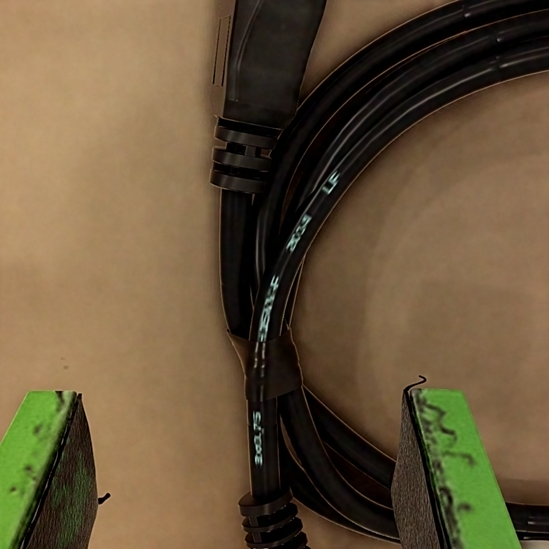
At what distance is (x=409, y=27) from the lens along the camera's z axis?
13.4cm

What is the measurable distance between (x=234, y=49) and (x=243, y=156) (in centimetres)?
2.0

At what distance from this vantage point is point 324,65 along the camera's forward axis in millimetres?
144

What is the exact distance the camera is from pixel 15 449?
0.268 ft

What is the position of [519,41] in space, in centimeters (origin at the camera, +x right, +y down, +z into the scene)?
(4.8, -4.6, 12.9)

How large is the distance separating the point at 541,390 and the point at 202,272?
0.088 m

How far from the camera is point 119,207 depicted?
15.2 cm

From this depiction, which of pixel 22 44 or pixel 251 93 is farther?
pixel 22 44

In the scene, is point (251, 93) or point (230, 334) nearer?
point (251, 93)

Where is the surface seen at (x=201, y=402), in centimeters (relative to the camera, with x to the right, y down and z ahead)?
(-1.8, 3.2, 16.4)

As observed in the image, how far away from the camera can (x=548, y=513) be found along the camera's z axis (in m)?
0.157

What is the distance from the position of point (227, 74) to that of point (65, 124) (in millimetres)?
45

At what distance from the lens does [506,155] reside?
0.488 ft

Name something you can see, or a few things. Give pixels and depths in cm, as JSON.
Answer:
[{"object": "black coiled power cable", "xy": [268, 81], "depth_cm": 12.4}]

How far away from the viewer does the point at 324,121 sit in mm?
137

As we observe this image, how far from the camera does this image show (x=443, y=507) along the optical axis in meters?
0.073

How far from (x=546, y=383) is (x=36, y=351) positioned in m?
0.125
